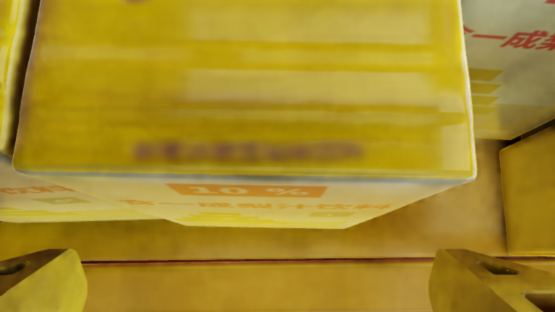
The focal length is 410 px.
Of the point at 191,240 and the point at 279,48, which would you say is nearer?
the point at 279,48

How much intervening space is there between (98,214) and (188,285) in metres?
0.04

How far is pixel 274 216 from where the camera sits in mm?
103

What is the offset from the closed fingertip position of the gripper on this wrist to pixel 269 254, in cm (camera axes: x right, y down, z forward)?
(0.1, 1.2, 6.1)

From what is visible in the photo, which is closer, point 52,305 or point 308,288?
point 52,305

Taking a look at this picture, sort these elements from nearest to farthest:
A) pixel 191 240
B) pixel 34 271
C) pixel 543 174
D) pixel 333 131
pixel 333 131, pixel 34 271, pixel 543 174, pixel 191 240

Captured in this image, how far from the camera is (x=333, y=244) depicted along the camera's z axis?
15.4 cm

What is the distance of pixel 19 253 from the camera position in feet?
0.50

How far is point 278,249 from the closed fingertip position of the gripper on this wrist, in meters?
0.06

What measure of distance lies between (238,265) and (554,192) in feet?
0.36

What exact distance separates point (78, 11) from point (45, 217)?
0.10 meters

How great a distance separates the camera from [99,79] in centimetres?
5.7

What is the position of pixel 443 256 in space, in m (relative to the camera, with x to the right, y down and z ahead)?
(0.035, 0.021, 0.087)

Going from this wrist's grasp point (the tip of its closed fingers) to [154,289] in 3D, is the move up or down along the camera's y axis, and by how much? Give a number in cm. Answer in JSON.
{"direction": "down", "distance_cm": 2.4}

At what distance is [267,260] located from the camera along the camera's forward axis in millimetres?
155

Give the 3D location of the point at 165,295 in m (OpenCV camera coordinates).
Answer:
(-0.042, 0.052, 0.152)

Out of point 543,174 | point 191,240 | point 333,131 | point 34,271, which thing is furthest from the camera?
point 191,240

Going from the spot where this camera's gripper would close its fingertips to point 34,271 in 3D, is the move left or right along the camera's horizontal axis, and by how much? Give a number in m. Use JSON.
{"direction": "left", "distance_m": 0.041}

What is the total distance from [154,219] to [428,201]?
0.11 meters

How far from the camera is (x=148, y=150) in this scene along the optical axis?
5.5 centimetres

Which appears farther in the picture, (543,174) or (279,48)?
(543,174)

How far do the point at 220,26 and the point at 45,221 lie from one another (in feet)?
0.42

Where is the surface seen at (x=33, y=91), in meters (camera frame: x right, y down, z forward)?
(-0.034, -0.009, 0.056)

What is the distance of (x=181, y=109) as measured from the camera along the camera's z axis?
2.20 inches

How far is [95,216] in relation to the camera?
136 millimetres

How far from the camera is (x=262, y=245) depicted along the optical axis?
154 mm

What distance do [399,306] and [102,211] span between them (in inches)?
4.33
